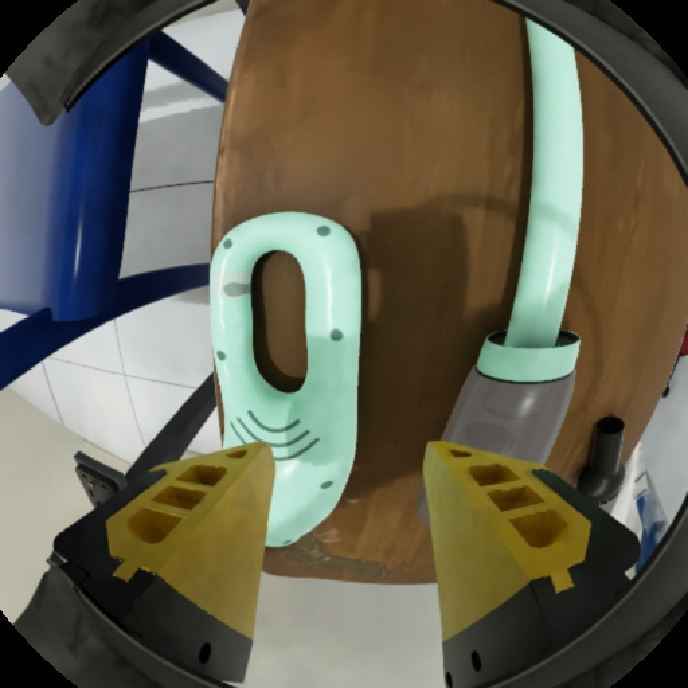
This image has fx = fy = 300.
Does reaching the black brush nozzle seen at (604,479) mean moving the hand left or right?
right

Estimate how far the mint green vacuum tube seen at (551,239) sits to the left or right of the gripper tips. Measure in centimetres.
10.6 centimetres right

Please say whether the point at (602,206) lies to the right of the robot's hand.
yes

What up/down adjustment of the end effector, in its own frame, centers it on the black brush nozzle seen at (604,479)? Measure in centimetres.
13.9 centimetres down

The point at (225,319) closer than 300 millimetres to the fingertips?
yes

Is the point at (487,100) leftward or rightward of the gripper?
right

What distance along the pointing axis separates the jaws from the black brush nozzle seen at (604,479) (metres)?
0.062 metres

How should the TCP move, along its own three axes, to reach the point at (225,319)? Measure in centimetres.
7.0 centimetres left; 1.7 centimetres up; 7.8 centimetres forward

